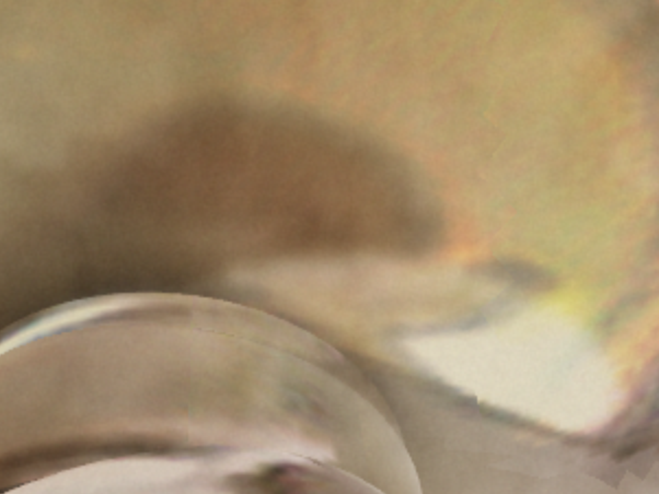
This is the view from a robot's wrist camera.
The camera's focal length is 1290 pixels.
The distance between the lens and the surface at <456, 189> is 12.5 cm.
The camera sees the surface at <202, 66> at a depth of 11.8 cm.
From the look of it, the surface at <565, 392> is 14.0 cm from the camera.
Seen from the camera, the surface at <548, 193> lies at a depth of 12.9 cm.
Going straight from the surface at <456, 189> to the surface at <565, 392> covers 2.9 cm.
